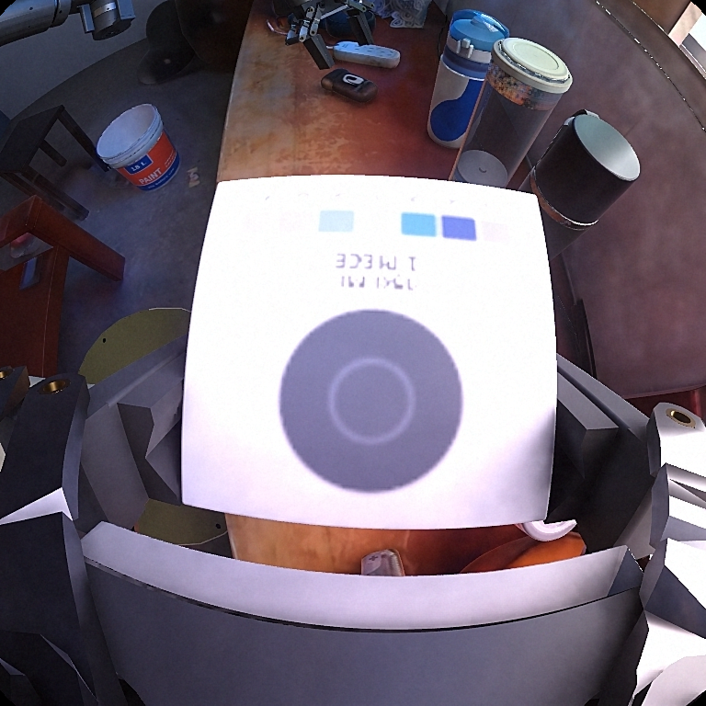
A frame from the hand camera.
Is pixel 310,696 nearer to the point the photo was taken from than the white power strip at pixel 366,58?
yes
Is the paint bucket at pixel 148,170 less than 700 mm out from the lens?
no
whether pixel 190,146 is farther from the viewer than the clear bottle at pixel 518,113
yes
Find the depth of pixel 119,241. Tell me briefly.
Relative to the camera, pixel 119,241 sits at a depth of 1133 mm.
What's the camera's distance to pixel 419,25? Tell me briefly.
From where the picture was taken, pixel 419,25 is about 458 mm away.
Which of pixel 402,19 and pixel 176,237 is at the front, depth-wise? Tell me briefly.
Comparing pixel 402,19 and pixel 176,237, the smaller distance from the camera belongs to pixel 402,19.
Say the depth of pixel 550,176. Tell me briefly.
Along the camera's viewing axis, pixel 550,176 is 179 mm out.
